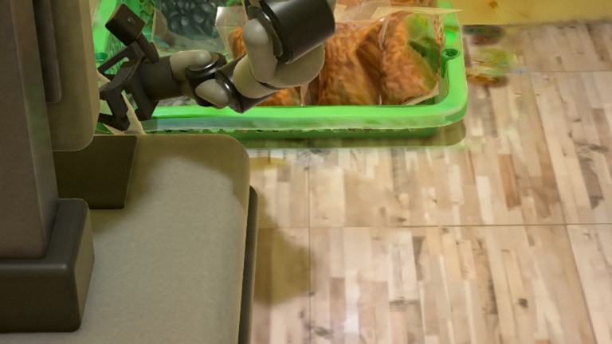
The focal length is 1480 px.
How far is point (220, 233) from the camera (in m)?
1.67
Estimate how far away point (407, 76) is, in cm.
212.8
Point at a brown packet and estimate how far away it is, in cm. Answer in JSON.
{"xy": [418, 63], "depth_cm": 213.9}
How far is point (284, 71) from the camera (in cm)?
163.3
